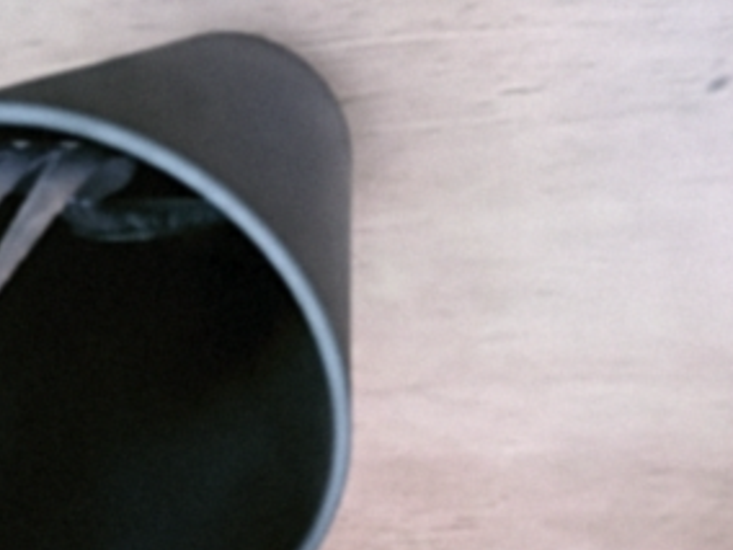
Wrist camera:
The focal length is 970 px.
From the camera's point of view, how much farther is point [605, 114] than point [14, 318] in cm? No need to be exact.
7
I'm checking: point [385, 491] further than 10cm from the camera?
yes
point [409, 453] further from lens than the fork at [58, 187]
yes
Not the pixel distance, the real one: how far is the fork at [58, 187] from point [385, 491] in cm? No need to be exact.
23
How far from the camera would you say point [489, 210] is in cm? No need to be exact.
28
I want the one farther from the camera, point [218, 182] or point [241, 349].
point [241, 349]
